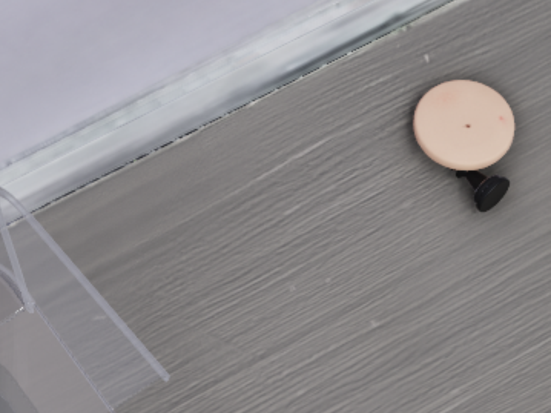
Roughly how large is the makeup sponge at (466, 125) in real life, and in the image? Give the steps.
True size ≈ 5.6 cm
Edges: (412, 125), (513, 125)
Size in the image = 513 - 412 = 101 px
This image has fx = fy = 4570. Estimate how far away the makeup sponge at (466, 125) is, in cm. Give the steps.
Distance from the camera = focal length · true size / size in the image = 4570 · 5.6 / 101 = 253.4 cm
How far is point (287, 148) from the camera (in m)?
2.569
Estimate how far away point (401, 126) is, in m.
2.571
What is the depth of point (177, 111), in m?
2.600
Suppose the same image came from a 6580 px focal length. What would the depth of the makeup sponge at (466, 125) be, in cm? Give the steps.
Distance from the camera = focal length · true size / size in the image = 6580 · 5.6 / 101 = 364.8 cm
